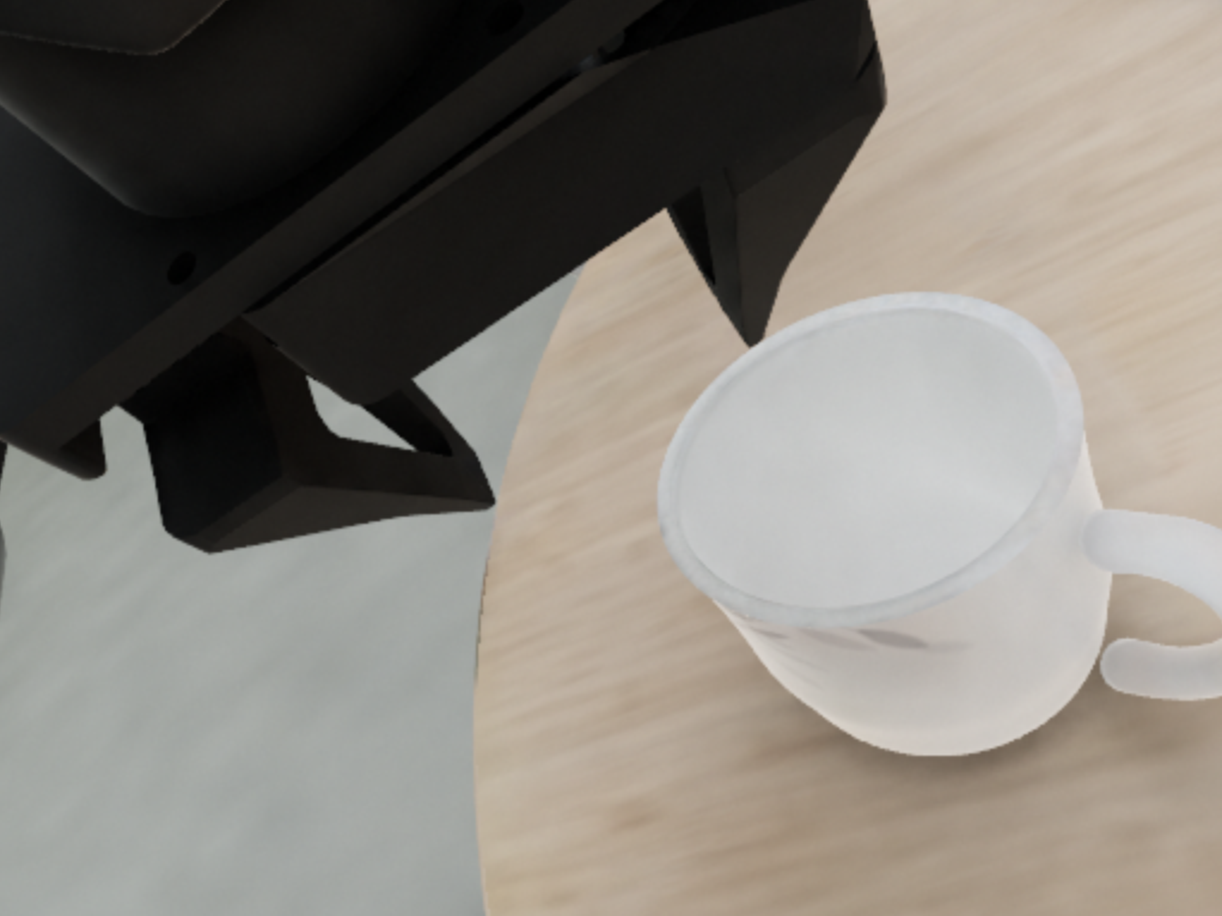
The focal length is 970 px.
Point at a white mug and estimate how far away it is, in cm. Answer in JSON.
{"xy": [912, 558], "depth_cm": 28.6}
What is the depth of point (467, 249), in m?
0.105
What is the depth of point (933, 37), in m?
0.434
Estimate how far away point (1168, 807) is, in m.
0.227
